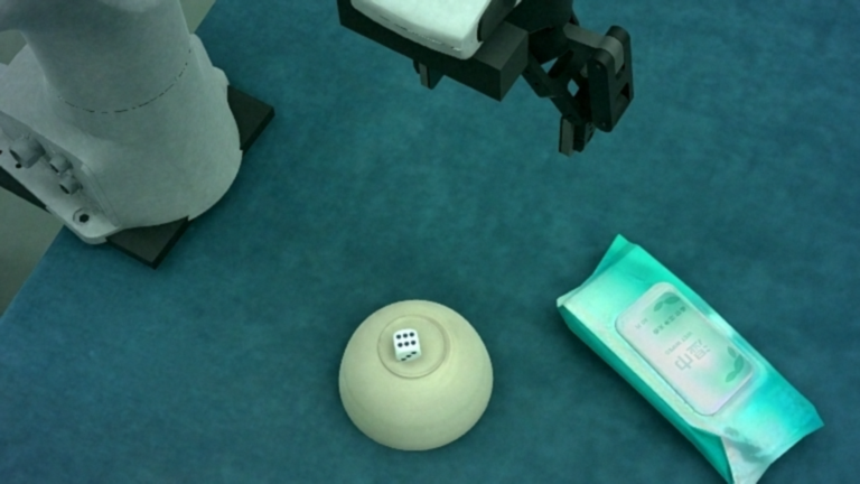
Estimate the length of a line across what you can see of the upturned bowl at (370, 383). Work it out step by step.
Physical span ~ 11.3 cm
Opposite edges: (339, 375), (492, 375)
Apparent span = 492 - 339 = 153 px
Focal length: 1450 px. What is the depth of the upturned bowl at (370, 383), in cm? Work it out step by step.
Distance = focal length * physical span / apparent span = 1450 * 11.3 / 153 = 107.1 cm
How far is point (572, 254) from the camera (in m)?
1.137
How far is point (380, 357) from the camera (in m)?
1.039
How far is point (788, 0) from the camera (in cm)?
125.3
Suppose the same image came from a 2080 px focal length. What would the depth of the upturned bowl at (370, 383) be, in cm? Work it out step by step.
Distance = focal length * physical span / apparent span = 2080 * 11.3 / 153 = 153.6 cm
